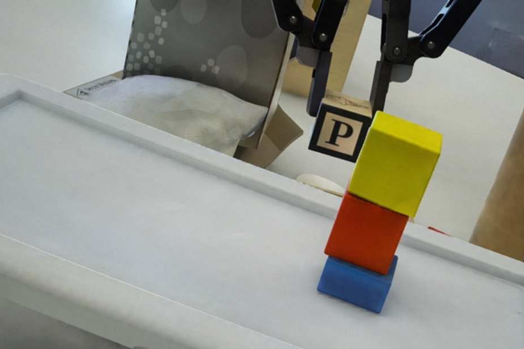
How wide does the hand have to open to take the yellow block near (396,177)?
3.1 centimetres
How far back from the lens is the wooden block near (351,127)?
61.1 centimetres
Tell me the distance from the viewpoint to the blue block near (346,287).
47.8 centimetres
